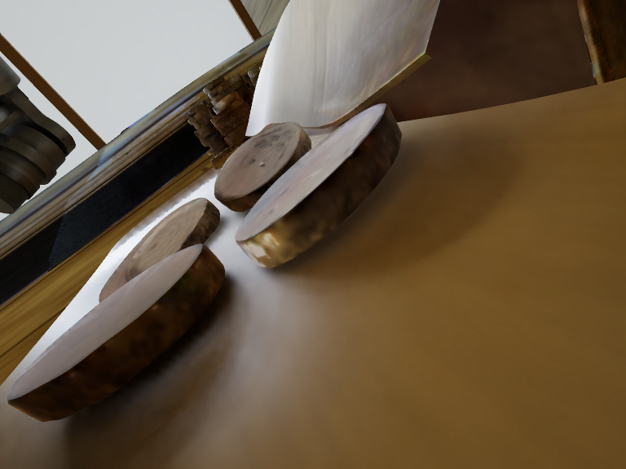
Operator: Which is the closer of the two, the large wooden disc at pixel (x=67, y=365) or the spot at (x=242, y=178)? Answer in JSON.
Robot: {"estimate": "large wooden disc at pixel (x=67, y=365)"}
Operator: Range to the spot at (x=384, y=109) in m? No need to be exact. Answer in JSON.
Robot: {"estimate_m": 0.09}
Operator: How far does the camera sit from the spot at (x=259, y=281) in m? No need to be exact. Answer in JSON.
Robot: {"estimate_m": 0.08}
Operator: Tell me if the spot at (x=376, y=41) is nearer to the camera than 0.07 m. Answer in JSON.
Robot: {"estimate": false}
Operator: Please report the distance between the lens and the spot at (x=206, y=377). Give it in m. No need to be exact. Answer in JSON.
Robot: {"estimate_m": 0.06}
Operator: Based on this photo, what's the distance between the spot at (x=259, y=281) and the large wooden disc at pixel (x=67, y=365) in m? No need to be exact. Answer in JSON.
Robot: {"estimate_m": 0.05}
